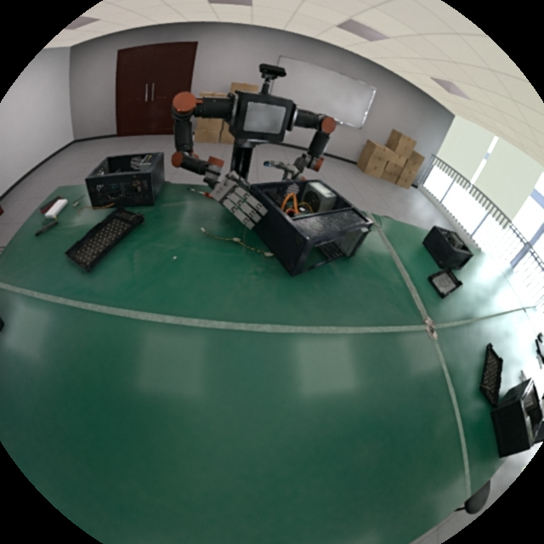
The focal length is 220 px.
Prompt: Tell me how far it is between the spot at pixel x=179, y=184 and the dark computer case at x=274, y=228. [mm]
Response: roughly 678 millimetres

Prompt: Tell me how far it is between the spot at pixel x=293, y=229 and the spot at pixel x=428, y=414. [mm]
Response: roughly 822 millimetres

Prompt: Tell me how far it is between the spot at pixel x=240, y=268 and the spot at pixel x=429, y=239. [mm]
Response: roughly 1270 millimetres

